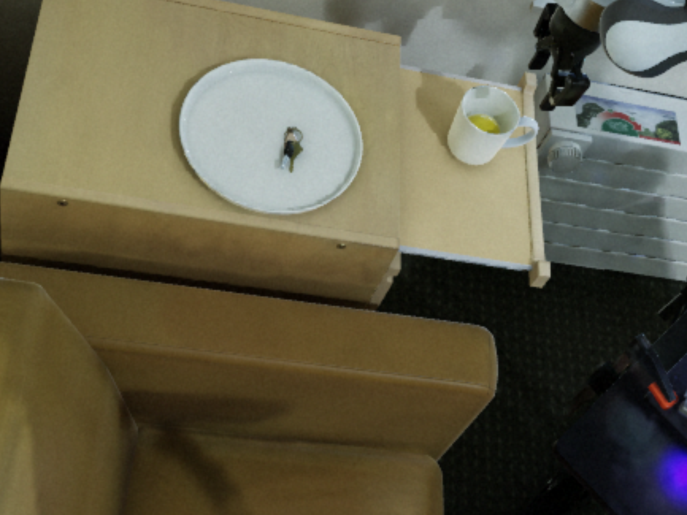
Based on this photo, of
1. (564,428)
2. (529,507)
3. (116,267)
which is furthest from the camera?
(564,428)

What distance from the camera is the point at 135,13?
1668mm

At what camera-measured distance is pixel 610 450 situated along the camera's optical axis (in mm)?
1497

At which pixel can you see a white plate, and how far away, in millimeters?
(221, 114), 1608 millimeters

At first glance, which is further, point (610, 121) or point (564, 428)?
point (564, 428)

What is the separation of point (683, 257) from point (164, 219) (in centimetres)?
122.0

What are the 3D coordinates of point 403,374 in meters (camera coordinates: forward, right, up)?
(1.526, 0.082, -0.160)

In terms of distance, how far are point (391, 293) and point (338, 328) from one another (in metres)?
0.853

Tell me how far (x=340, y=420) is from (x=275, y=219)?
1.061 ft

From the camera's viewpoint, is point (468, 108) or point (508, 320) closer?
point (468, 108)

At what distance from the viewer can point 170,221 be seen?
60.25 inches

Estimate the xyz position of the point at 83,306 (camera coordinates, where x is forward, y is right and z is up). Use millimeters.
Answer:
(1471, -338, -64)

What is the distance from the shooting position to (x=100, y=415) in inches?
57.01

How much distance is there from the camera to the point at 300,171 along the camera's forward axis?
5.230 ft

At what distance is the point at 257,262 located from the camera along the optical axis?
5.322 ft

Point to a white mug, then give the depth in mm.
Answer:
(483, 143), 1660 mm

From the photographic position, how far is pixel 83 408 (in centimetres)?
139.0

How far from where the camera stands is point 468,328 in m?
1.582

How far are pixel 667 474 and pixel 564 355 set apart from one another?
36.03 inches
